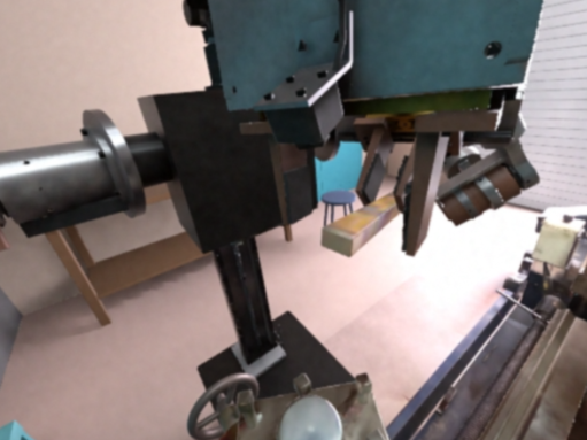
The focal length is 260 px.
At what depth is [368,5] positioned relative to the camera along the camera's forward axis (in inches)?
3.80

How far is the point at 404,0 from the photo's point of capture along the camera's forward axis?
89mm

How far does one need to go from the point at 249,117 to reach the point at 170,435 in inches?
59.09

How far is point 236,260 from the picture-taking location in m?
0.902

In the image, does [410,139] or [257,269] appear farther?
[257,269]

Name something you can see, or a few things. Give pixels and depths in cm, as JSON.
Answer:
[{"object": "handwheel", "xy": [231, 430], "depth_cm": 41.9}]

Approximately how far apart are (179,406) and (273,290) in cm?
90.7

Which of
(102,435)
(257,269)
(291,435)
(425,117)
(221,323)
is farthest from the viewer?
(221,323)

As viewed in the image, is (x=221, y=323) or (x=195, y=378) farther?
(x=221, y=323)

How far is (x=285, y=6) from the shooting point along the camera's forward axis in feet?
0.383

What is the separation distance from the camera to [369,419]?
215 millimetres

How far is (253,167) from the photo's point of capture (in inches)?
19.99

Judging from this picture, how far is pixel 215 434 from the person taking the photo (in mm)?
490

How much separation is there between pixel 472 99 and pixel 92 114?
1.548 ft

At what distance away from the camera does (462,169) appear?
18.17 inches

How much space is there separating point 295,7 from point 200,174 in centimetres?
37.8

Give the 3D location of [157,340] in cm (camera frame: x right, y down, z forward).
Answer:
(-87.5, 78.7, 175.5)

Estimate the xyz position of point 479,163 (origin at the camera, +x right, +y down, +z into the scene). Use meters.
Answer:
(0.314, -0.094, 0.424)
